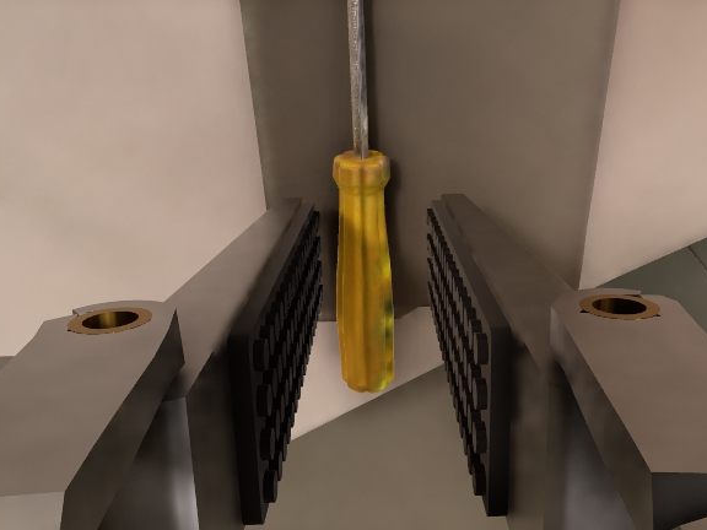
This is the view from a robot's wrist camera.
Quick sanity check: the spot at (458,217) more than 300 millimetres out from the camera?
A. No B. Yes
A. No
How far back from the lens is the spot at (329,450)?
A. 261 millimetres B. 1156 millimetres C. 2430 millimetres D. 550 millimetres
A. 261 millimetres
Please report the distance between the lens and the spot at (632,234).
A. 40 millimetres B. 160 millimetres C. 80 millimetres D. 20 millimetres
B. 160 millimetres
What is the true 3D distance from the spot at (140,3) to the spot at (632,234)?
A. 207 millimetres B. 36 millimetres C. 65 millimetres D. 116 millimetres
D. 116 millimetres
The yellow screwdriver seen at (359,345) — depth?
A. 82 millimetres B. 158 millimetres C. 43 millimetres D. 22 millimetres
B. 158 millimetres
